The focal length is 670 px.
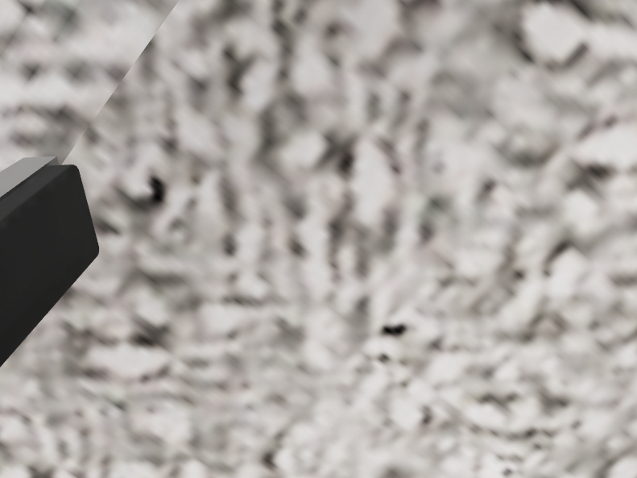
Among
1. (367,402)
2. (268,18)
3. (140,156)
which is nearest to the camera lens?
(268,18)

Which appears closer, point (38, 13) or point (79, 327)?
point (38, 13)

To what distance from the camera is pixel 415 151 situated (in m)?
0.190

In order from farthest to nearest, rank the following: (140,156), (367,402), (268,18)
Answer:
(367,402), (140,156), (268,18)

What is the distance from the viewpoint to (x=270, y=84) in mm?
189

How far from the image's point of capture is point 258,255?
0.210 m

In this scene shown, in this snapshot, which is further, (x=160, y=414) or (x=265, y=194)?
(x=160, y=414)

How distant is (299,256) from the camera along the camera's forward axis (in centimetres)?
20.8

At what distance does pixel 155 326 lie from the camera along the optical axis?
22.5 cm

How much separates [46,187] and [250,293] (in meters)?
0.140

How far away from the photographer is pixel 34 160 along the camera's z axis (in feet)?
0.278

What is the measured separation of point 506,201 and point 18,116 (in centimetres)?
14.4

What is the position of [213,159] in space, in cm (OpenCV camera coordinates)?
(-3.0, -2.3, 20.0)

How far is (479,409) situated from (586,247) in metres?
0.067

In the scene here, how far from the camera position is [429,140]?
189 millimetres

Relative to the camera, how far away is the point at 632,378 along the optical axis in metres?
0.210

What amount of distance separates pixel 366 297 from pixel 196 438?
0.082 metres

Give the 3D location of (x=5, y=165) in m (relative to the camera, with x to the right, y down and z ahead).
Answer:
(-0.092, -0.022, 0.210)

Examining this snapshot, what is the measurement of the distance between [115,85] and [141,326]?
7.8 cm

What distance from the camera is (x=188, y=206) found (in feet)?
0.678

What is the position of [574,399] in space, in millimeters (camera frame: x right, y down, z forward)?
(85, 53, 216)

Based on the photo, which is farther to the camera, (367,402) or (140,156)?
(367,402)

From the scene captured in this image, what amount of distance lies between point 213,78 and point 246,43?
0.046ft
